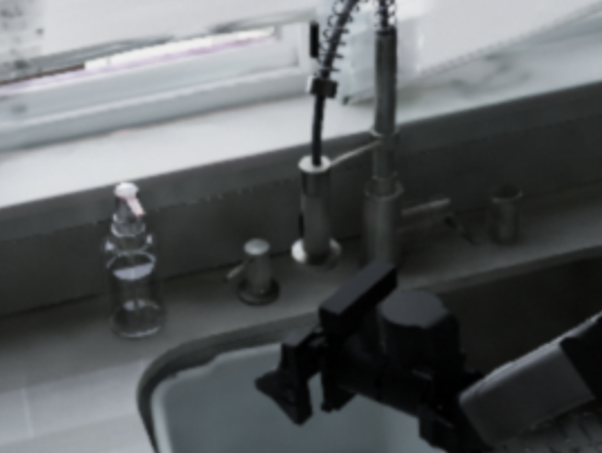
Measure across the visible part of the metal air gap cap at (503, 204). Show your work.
Real span ≈ 7.8 cm
Edge pixels: (503, 182), (503, 244)
Span in pixels = 244 - 182 = 62 px
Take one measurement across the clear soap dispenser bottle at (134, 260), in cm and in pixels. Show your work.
Real span ≈ 7.0 cm
Edge pixels: (100, 264), (160, 258)
Span in pixels = √((160 - 100)² + (264 - 258)²) = 60 px
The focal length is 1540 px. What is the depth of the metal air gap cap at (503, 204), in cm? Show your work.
Distance = focal length · real span / span in pixels = 1540 · 7.8 / 62 = 193.7 cm
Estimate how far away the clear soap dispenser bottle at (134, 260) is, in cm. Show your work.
Distance = focal length · real span / span in pixels = 1540 · 7.0 / 60 = 179.7 cm
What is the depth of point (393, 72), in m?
1.738
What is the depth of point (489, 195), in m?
1.917
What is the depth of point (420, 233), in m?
1.885
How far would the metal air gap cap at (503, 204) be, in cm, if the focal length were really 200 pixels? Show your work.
Distance = focal length · real span / span in pixels = 200 · 7.8 / 62 = 25.2 cm
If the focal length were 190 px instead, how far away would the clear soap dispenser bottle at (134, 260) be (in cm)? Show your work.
Distance = focal length · real span / span in pixels = 190 · 7.0 / 60 = 22.2 cm
